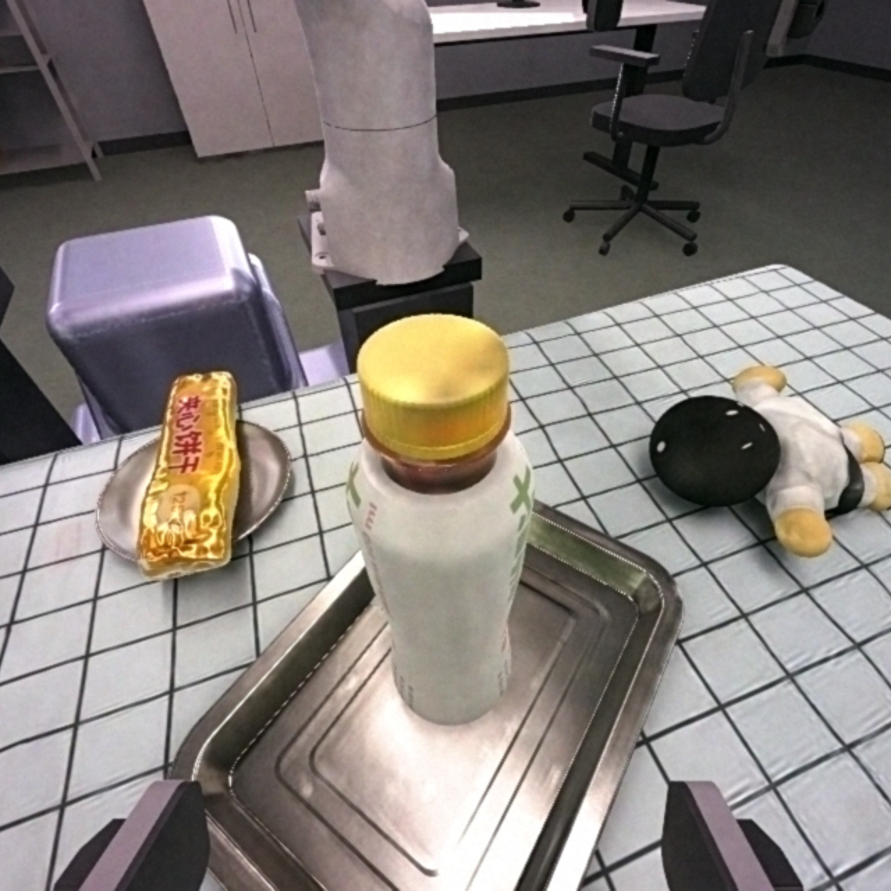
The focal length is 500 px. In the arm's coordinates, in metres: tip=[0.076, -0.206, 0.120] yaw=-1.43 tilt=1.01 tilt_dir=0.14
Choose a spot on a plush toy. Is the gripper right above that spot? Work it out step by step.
Plush toy: at (756, 451)
Where the gripper would land: (453, 865)
Gap right in the picture ≈ 0.186 m
Gap up in the picture ≈ 0.192 m
Picture right, in the arm's axes = (cos(yaw), sin(yaw)) = (cos(-1.43), sin(-1.43)) = (0.140, -0.990)
Picture up, in the arm's axes = (-sin(yaw), cos(yaw)) = (0.990, 0.140)
Move = gap right × picture right + gap up × picture up = 0.186 × (0.140, -0.990) + 0.192 × (0.990, 0.140) = (0.216, -0.157) m
Goal = tip + move = (0.076, -0.206) + (0.216, -0.157) = (0.292, -0.363) m
Distance to move = √(0.216² + (-0.157)²) = 0.267 m
Lined up (within 0.02 m)? 0.267 ≥ 0.02, so no
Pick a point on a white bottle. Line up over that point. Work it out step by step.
White bottle: at (440, 556)
Where the gripper would land: (453, 865)
Gap right in the picture ≈ -0.001 m
Gap up in the picture ≈ 0.056 m
Picture right, in the arm's axes = (cos(yaw), sin(yaw)) = (cos(-1.43), sin(-1.43)) = (0.140, -0.990)
Picture up, in the arm's axes = (-sin(yaw), cos(yaw)) = (0.990, 0.140)
Move = gap right × picture right + gap up × picture up = -0.001 × (0.140, -0.990) + 0.056 × (0.990, 0.140) = (0.055, 0.009) m
Goal = tip + move = (0.076, -0.206) + (0.055, 0.009) = (0.131, -0.197) m
Distance to move = √(0.055² + 0.009²) = 0.056 m
Lined up before moving (within 0.02 m)? 0.056 ≥ 0.02, so no
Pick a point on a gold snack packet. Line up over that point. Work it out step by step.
Gold snack packet: at (187, 451)
Where the gripper would land: (453, 865)
Gap right in the picture ≈ -0.168 m
Gap up in the picture ≈ 0.197 m
Picture right, in the arm's axes = (cos(yaw), sin(yaw)) = (cos(-1.43), sin(-1.43)) = (0.140, -0.990)
Picture up, in the arm's axes = (-sin(yaw), cos(yaw)) = (0.990, 0.140)
Move = gap right × picture right + gap up × picture up = -0.168 × (0.140, -0.990) + 0.197 × (0.990, 0.140) = (0.172, 0.194) m
Goal = tip + move = (0.076, -0.206) + (0.172, 0.194) = (0.248, -0.012) m
Distance to move = √(0.172² + 0.194²) = 0.259 m
Lined up before moving (within 0.02 m)? 0.259 ≥ 0.02, so no
